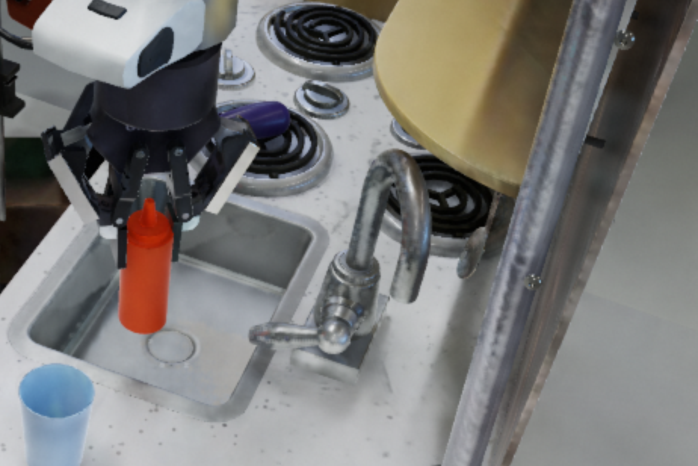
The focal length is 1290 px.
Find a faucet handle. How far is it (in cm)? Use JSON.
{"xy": [328, 336], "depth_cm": 90.8}
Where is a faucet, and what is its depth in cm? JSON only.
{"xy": [375, 185], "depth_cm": 86.9}
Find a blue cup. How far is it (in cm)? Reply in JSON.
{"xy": [62, 412], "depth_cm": 86.1}
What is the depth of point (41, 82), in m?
2.180
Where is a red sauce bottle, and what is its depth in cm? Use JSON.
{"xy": [141, 309], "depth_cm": 87.7}
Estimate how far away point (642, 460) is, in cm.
169.6
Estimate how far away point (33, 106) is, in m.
2.126
